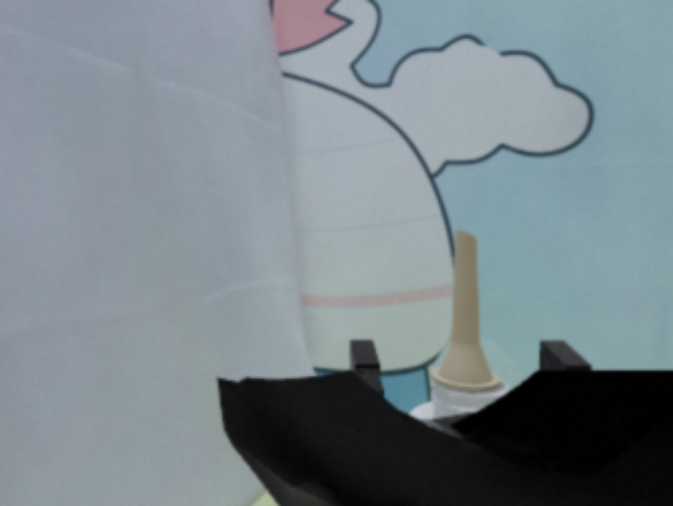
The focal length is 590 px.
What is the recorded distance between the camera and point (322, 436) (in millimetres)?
18

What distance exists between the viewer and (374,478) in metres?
0.019

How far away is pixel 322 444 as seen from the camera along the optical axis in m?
0.018

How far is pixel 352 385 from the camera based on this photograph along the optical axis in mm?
18

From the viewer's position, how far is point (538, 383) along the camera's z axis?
0.017 metres

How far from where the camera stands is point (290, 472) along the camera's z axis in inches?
0.70

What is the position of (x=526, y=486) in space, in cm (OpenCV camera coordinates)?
(0.5, 0.6, 1.9)

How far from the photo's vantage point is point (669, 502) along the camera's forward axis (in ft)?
0.063

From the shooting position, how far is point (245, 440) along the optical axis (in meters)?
0.017

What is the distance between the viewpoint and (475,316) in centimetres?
19.8
